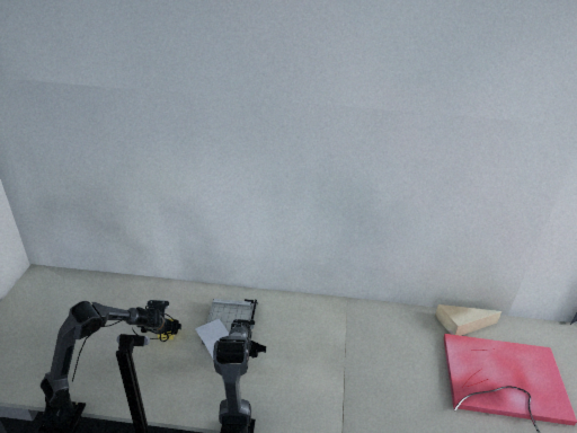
I need to know: is point [333, 162] nearer the camera than point [357, 65] is?
A. No B. Yes
A
Compute the norm of the vector from point [317, 224] to the grey paper cutter at [224, 314].
A. 2.6 ft B. 3.9 ft C. 1.8 ft D. 1.2 ft
C
what depth is the beige block at [480, 319] at
A. 3.3 ft B. 13.9 ft C. 6.8 ft D. 28.6 ft
C
